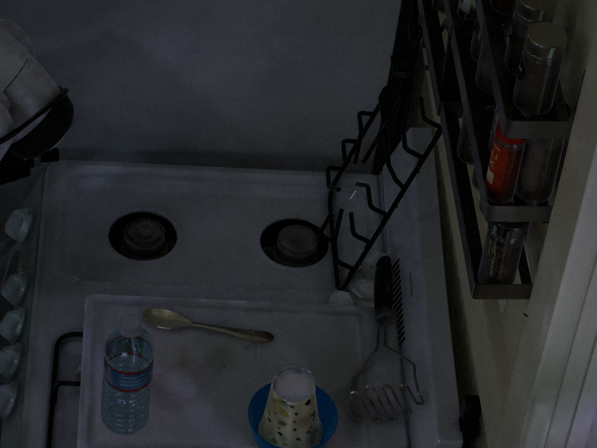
Out of the stove grate located at column 56, row 351 and the spice jar located at column 536, row 66, which is closer in?
The spice jar is nearer the lens.
What's the camera's distance to the water bottle located at column 132, row 373?
I'd say 2.54 meters.
I want to know how far the stove knob located at column 22, row 220 is from the camera.
Looks like 3.01 meters.
What's the distance from my viewpoint to the spot at pixel column 198, row 322?
I'd say 2.79 meters.
